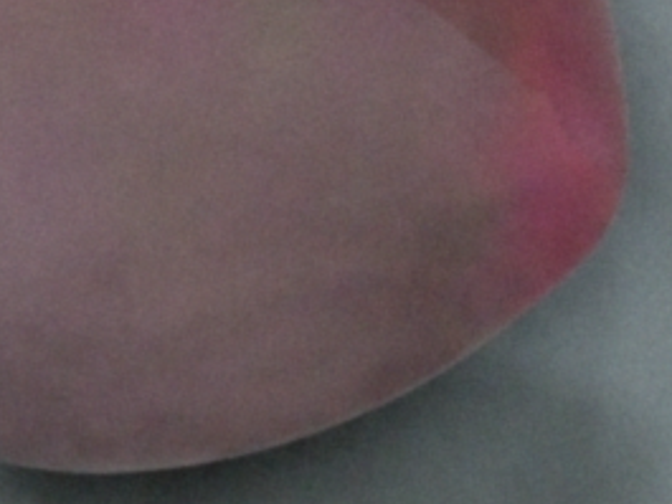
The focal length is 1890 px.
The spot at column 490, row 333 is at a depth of 0.134 meters.
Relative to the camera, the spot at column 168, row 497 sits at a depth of 0.154 meters.
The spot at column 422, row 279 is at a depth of 0.123 meters.
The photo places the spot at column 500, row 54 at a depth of 0.119 meters.
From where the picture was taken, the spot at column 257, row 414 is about 0.130 meters away.
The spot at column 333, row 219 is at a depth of 0.116 meters.
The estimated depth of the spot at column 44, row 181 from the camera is 0.110 meters.
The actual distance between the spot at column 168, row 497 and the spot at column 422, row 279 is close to 0.041 meters.
